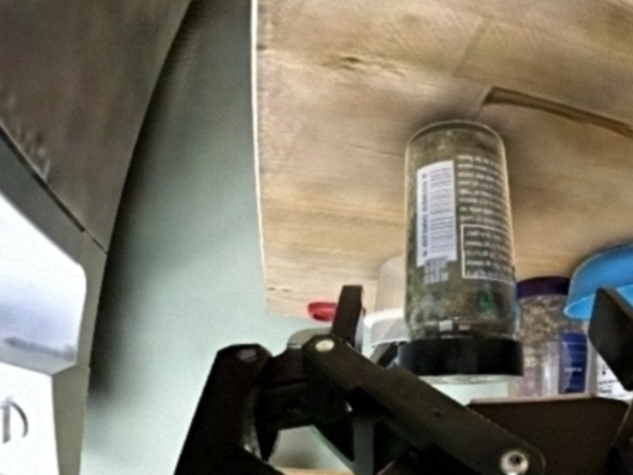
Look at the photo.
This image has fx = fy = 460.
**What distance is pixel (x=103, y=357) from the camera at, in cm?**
roughly 56.7 cm

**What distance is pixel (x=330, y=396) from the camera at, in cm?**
roughly 10.8 cm

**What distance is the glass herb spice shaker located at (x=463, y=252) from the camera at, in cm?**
roughly 15.7 cm

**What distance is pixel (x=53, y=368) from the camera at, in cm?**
roughly 40.0 cm

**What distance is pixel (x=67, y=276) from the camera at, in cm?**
roughly 46.3 cm

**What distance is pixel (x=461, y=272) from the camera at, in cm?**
roughly 15.5 cm

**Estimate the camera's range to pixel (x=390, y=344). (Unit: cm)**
roughly 30.4 cm

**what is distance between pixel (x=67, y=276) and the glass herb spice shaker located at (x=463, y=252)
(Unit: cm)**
roughly 45.5 cm

